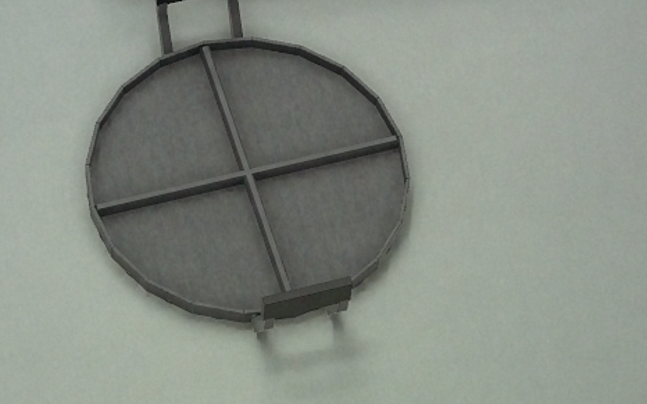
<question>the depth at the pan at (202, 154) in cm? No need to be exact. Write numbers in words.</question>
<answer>One hundred seventy-one centimetres.</answer>
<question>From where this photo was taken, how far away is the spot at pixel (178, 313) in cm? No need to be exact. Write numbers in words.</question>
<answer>One hundred sixty-seven centimetres.</answer>
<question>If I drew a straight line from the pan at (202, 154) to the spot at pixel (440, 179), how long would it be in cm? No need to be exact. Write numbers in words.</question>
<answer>Thirteen centimetres.</answer>
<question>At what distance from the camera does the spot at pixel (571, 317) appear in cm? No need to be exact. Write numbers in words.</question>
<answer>One hundred sixty-eight centimetres.</answer>
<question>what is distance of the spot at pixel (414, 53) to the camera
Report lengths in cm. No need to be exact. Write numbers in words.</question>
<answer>One hundred seventy-six centimetres.</answer>
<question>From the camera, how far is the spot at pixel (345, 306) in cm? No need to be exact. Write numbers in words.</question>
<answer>One hundred sixty-four centimetres.</answer>
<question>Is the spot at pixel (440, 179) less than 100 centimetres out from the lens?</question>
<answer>Nope.</answer>
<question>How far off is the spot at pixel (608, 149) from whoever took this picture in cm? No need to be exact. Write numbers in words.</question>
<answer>One hundred seventy-three centimetres.</answer>
